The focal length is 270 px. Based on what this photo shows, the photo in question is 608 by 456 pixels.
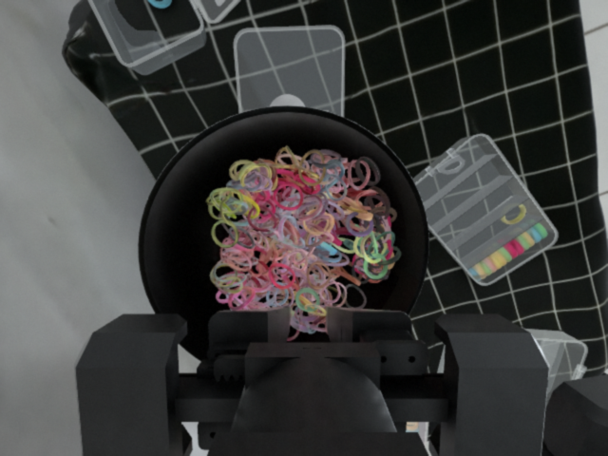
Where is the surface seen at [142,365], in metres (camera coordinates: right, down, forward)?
(-0.060, 0.051, 0.100)

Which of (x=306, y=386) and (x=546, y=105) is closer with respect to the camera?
(x=306, y=386)

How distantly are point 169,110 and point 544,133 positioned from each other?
0.301 meters

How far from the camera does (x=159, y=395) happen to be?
0.101m

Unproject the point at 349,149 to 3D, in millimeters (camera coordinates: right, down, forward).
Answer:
(30, -53, 181)

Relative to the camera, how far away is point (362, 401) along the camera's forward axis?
7.9cm

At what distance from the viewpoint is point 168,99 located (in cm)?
20.7

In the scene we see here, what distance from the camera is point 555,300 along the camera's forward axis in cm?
25.7

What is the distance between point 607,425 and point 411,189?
0.149 meters

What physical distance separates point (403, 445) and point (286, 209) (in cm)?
14.8

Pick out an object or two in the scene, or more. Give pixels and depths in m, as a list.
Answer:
- clear compartment box (475,198): 0.229 m
- small clear hinged box (137,55): 0.193 m

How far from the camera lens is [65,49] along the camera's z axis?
197 mm

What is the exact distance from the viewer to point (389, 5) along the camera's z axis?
0.198 m

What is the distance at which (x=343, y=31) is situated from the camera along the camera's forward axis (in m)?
0.202

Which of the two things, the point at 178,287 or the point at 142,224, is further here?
the point at 178,287

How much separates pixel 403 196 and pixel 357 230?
0.142 ft

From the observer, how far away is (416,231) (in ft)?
0.586

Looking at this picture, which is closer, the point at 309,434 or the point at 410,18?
the point at 309,434
